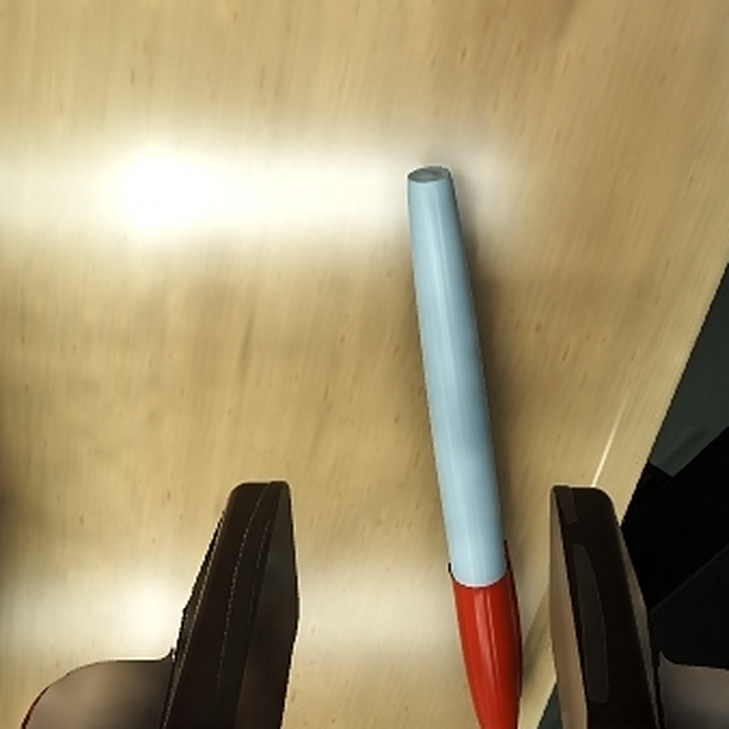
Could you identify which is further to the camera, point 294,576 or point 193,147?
point 193,147

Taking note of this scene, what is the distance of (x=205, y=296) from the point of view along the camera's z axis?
0.610ft

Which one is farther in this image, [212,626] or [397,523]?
[397,523]

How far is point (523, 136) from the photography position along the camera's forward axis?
16.6cm

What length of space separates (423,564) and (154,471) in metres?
0.059

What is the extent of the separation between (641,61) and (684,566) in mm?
781

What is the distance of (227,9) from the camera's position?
15.8 centimetres

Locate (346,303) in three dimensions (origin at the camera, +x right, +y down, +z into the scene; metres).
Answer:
(-0.003, -0.011, 0.185)

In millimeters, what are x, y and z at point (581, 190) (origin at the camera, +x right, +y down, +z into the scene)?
(37, -30, 170)

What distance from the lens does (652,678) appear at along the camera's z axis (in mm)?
92

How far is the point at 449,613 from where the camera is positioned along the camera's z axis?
0.742 feet

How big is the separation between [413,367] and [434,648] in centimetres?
7.5

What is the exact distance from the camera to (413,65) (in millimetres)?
160

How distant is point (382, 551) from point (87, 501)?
0.061 m

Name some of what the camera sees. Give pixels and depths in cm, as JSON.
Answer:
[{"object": "marker", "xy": [475, 540], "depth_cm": 19.8}]

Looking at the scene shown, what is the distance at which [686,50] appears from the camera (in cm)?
15.6

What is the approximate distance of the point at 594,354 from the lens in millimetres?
188

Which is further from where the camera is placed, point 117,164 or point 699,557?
point 699,557
